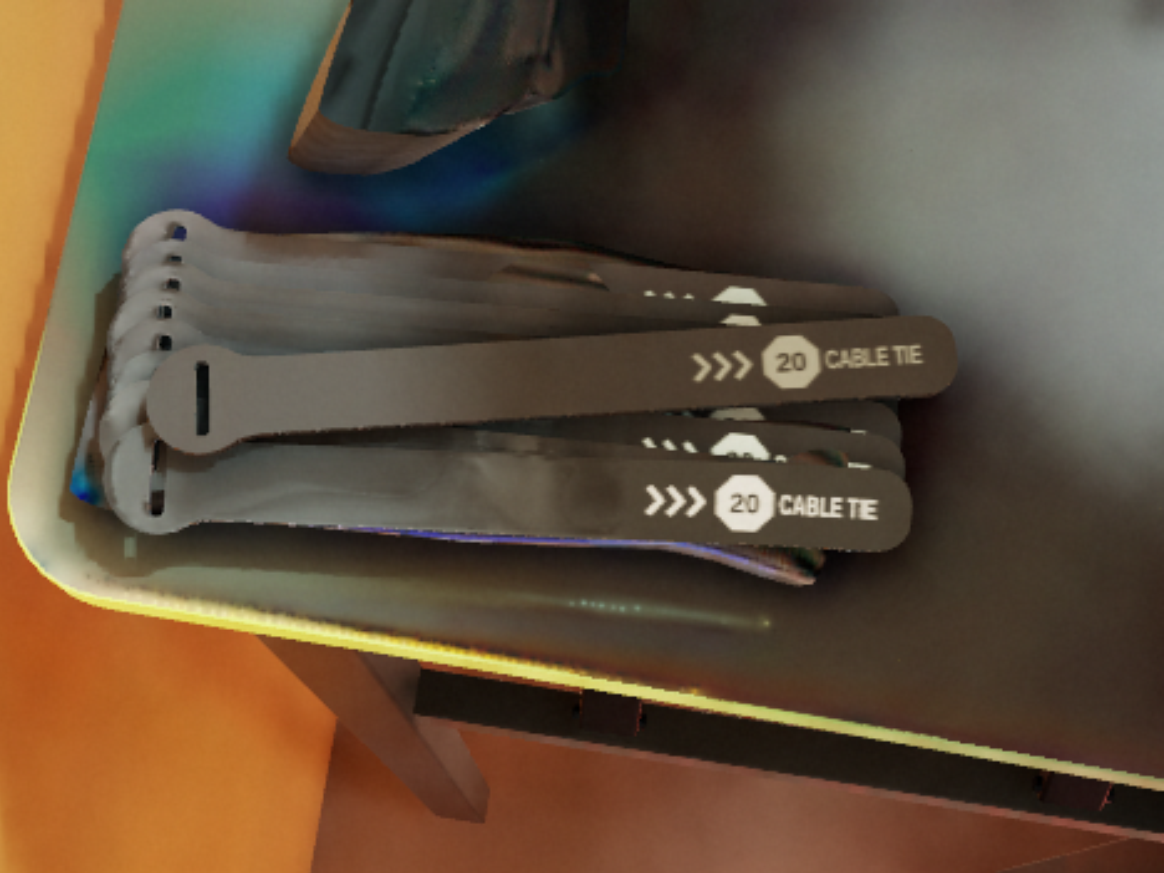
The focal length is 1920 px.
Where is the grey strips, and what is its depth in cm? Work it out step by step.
Position in the image: (707, 491)
Endpoints: (102, 475), (910, 525)
Apparent span = √((910 − 102)² + (525 − 475)²) = 810 px
Actual span ≈ 20.3 cm
Distance from the camera = focal length × actual span ÷ apparent span = 1920 × 20.3 ÷ 810 = 48.1 cm
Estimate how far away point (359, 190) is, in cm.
52.8
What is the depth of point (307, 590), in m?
0.500
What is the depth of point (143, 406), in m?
0.497
